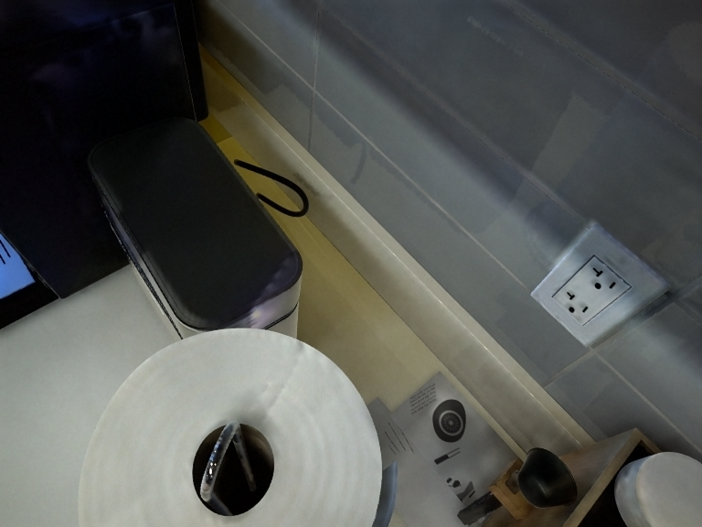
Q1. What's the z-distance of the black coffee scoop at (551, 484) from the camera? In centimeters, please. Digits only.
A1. 36.7

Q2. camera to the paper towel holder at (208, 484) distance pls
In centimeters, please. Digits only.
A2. 21.4

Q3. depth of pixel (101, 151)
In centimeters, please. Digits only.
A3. 46.8

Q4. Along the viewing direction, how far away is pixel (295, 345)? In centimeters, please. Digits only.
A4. 27.8

